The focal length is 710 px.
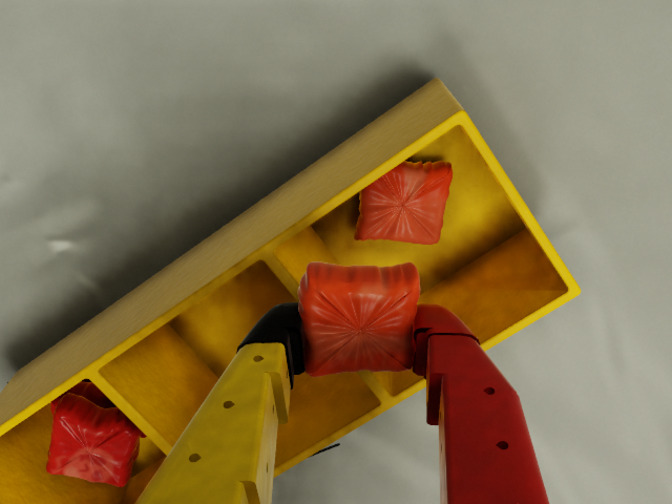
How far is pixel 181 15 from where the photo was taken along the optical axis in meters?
0.169

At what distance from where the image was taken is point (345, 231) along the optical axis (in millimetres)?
187

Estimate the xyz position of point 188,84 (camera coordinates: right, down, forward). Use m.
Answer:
(-0.036, -0.041, 0.175)

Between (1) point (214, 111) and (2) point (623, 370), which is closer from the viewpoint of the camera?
(1) point (214, 111)

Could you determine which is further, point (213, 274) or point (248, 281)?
point (248, 281)

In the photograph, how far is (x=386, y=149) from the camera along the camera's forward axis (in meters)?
0.147

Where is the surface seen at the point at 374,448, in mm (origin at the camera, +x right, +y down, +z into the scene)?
(12, 60, 216)

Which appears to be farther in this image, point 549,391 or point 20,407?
point 549,391

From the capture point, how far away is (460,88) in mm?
175

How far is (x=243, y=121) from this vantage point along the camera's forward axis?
0.585ft

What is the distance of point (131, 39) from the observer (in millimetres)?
171

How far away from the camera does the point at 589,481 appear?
220 millimetres

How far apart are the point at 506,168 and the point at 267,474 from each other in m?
0.107

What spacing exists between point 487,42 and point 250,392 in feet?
0.348

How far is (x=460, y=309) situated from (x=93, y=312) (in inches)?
3.94

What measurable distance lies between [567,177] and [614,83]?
0.026 meters

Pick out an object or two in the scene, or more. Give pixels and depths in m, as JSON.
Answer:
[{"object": "red candy", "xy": [85, 446], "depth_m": 0.177}, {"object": "orange candy", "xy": [360, 310], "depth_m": 0.122}]

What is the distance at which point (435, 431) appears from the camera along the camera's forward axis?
0.700 feet
